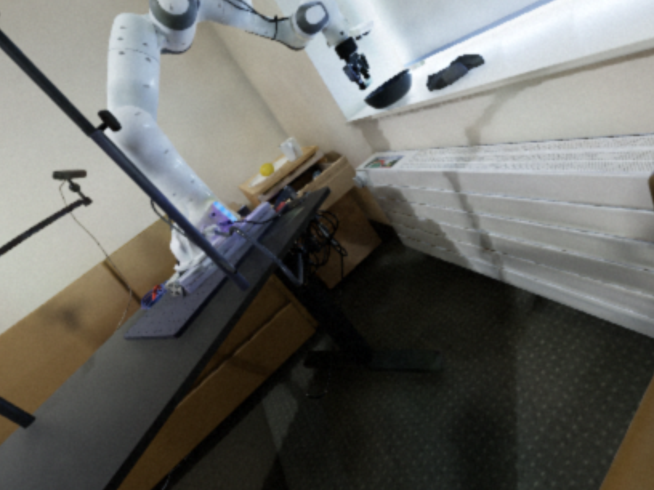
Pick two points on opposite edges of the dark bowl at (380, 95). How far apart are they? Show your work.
Actual span ≈ 16.0 cm
Opposite edges: (370, 105), (411, 78)
Span in the image = √((411 - 370)² + (105 - 78)²) = 49 px
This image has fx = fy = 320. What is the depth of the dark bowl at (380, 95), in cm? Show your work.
Distance from the camera = focal length × actual span / span in the image = 320 × 16.0 / 49 = 104.5 cm
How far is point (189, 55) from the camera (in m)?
1.95
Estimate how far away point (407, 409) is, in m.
1.06
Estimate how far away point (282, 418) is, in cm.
133.1
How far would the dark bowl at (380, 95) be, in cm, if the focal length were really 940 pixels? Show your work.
Distance from the camera = focal length × actual span / span in the image = 940 × 16.0 / 49 = 306.9 cm
